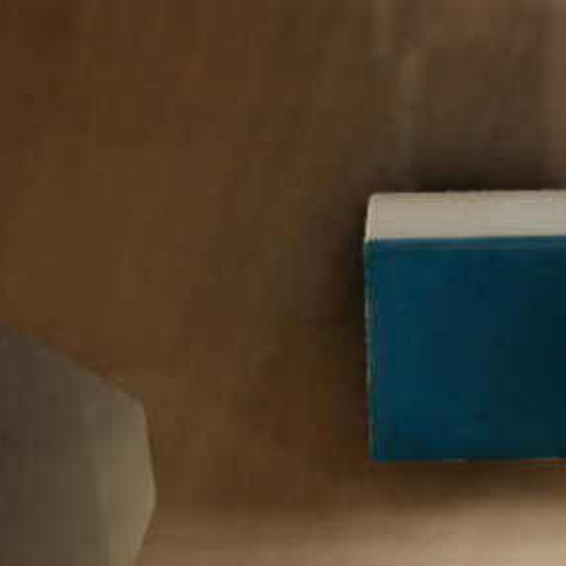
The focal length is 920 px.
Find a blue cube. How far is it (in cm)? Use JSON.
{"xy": [535, 270], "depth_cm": 10.9}
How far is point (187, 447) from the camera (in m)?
0.149
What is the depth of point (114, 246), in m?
0.139
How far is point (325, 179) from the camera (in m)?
0.136
